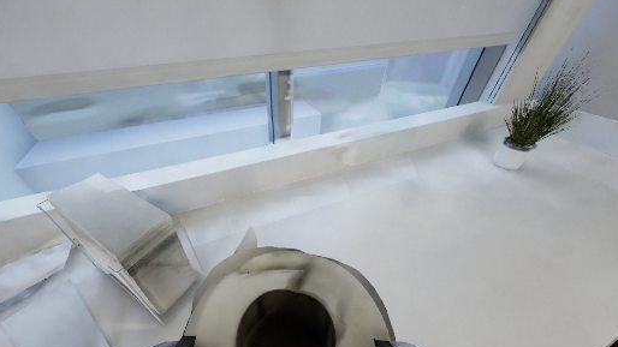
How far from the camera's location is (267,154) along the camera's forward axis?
0.637 metres

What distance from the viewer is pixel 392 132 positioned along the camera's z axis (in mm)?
794

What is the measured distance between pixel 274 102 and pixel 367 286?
61.5cm

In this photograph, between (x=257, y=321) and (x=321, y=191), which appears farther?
(x=321, y=191)

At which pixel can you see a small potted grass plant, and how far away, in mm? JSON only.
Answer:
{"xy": [526, 147], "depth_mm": 805}

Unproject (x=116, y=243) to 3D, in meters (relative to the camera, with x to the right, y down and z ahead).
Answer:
(-0.278, 0.100, 0.284)

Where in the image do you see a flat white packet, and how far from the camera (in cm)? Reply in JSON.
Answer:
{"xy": [12, 283], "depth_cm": 35.0}

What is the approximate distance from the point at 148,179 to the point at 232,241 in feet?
0.855

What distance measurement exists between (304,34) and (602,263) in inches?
32.12

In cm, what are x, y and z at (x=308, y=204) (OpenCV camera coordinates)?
(-1.2, 9.1, 63.1)

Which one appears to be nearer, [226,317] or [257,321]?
[226,317]

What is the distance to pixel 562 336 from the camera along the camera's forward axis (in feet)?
1.375

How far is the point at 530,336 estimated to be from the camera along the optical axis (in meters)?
0.413

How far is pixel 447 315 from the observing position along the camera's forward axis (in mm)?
427

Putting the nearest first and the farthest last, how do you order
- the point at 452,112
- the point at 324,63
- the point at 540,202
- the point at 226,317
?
the point at 226,317
the point at 324,63
the point at 540,202
the point at 452,112

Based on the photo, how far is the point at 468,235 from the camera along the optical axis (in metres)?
0.585

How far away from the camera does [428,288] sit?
1.523 ft

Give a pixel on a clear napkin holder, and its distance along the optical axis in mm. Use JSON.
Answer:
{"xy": [149, 273], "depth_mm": 298}

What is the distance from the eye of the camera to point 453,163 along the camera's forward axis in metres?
0.846

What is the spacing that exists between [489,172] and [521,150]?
95 millimetres
